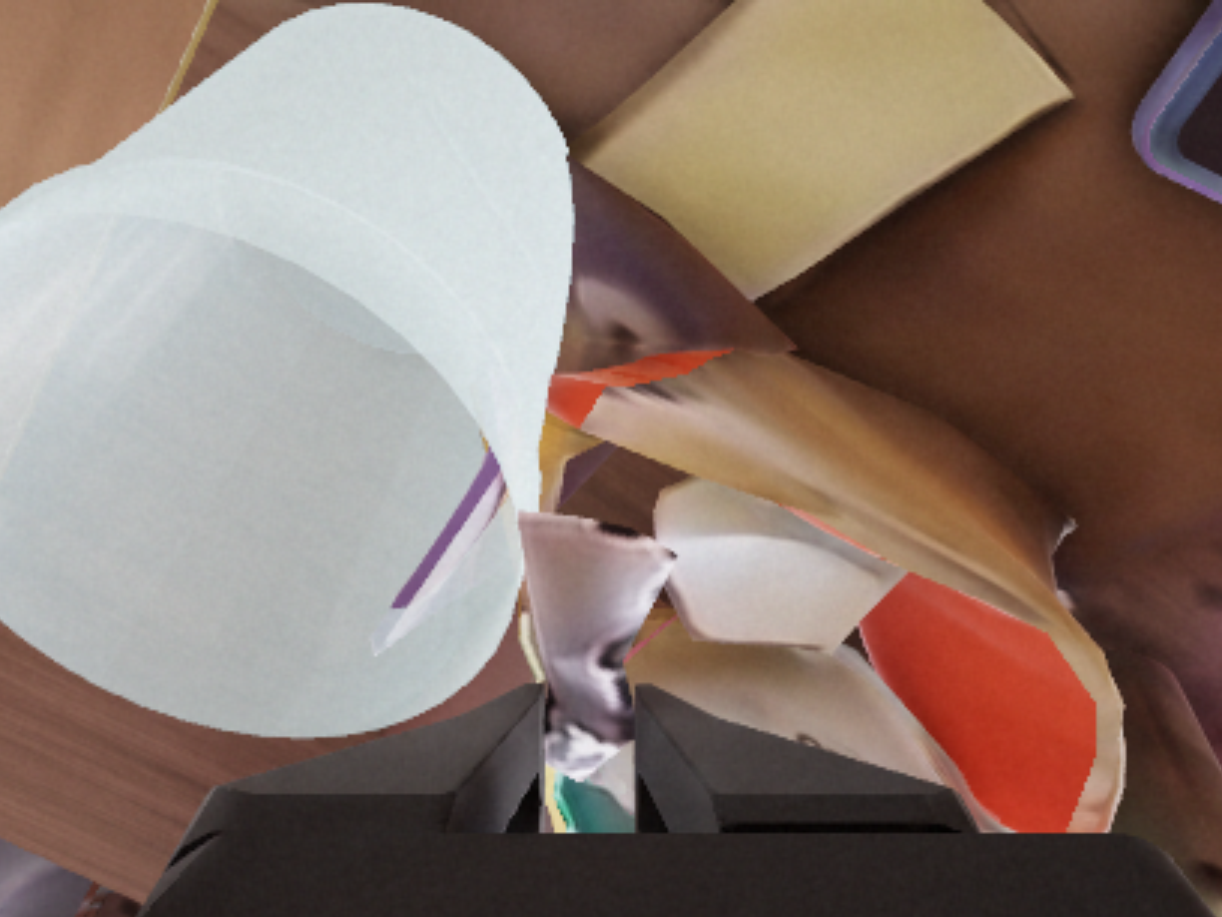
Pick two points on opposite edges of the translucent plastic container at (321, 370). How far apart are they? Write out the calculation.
Actual size ≈ 11.5 cm
Edges: (120, 143), (468, 680)
Apparent size = √((468 − 120)² + (680 − 143)²) = 640 px
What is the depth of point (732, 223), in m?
0.301
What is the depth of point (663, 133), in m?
0.287
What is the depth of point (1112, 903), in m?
0.071
